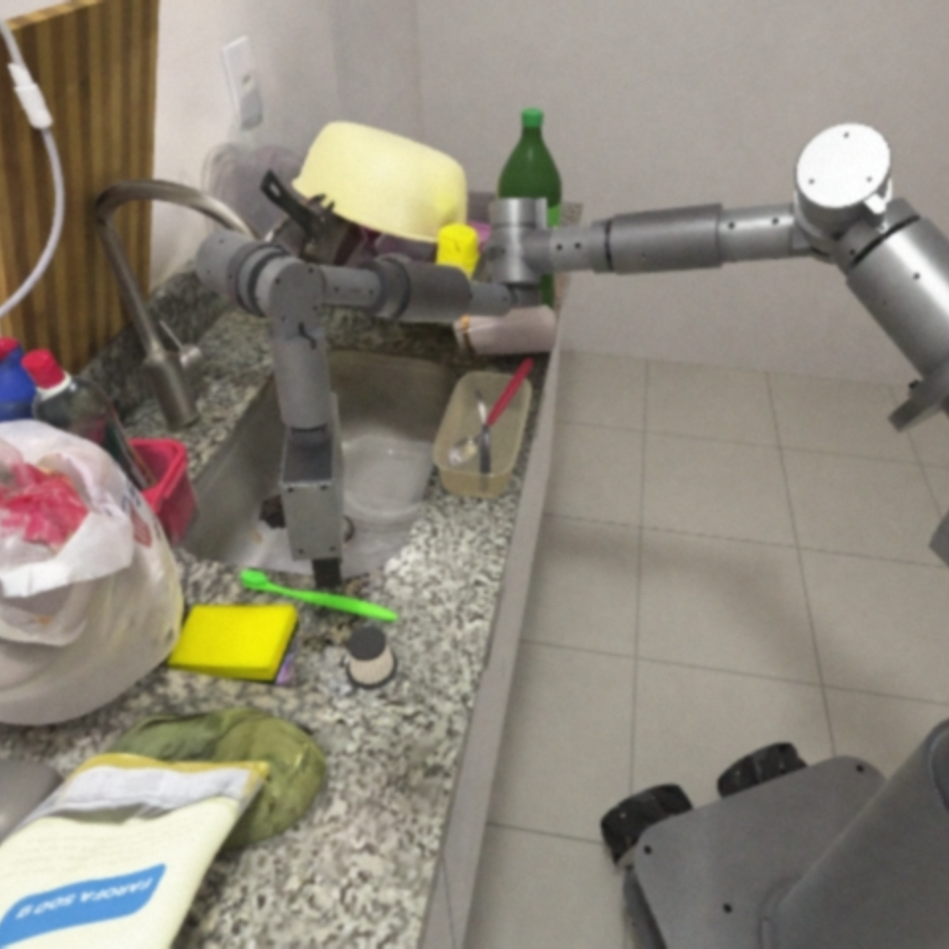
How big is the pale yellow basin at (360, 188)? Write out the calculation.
True span: about 27.0 cm
Opposite edges: (308, 151), (466, 214)
Span in pixels = sqrt((466 - 308)^2 + (214 - 151)^2) = 170 px
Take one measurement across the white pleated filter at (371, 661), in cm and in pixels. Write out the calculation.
True span: about 6.2 cm
Opposite edges: (371, 627), (371, 690)
Span in pixels = 690 - 627 = 63 px
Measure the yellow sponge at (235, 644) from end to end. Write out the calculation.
True span: about 11.5 cm
Opposite edges: (173, 644), (290, 644)
Span in pixels = 290 - 173 = 117 px
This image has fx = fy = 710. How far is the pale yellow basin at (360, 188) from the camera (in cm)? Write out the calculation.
Distance from the camera = focal length * true span / span in pixels = 710 * 27.0 / 170 = 112.8 cm
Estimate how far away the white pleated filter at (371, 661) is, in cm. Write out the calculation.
Distance from the camera = focal length * true span / span in pixels = 710 * 6.2 / 63 = 69.9 cm
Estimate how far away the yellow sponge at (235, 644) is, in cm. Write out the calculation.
Distance from the camera = focal length * true span / span in pixels = 710 * 11.5 / 117 = 69.8 cm
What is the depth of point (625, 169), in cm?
228.0
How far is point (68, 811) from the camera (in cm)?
50.1
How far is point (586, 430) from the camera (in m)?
2.413
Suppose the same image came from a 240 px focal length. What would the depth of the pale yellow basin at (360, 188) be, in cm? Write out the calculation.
Distance from the camera = focal length * true span / span in pixels = 240 * 27.0 / 170 = 38.1 cm
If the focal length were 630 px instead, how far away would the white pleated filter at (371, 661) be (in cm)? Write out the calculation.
Distance from the camera = focal length * true span / span in pixels = 630 * 6.2 / 63 = 62.0 cm
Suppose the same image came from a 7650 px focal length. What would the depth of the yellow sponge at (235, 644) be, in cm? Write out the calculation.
Distance from the camera = focal length * true span / span in pixels = 7650 * 11.5 / 117 = 751.9 cm
